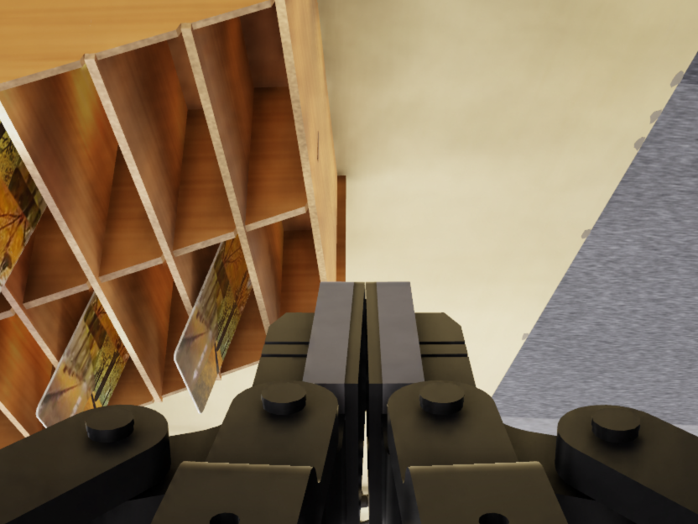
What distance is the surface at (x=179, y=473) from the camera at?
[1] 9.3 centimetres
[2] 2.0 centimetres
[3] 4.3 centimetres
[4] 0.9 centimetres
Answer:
[1]
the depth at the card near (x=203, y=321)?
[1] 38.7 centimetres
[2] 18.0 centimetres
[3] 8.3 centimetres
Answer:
[1]
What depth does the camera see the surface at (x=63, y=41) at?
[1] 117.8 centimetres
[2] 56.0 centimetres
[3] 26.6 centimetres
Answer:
[3]
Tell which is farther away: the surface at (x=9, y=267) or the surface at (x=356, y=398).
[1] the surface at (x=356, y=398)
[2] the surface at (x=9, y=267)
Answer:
[2]
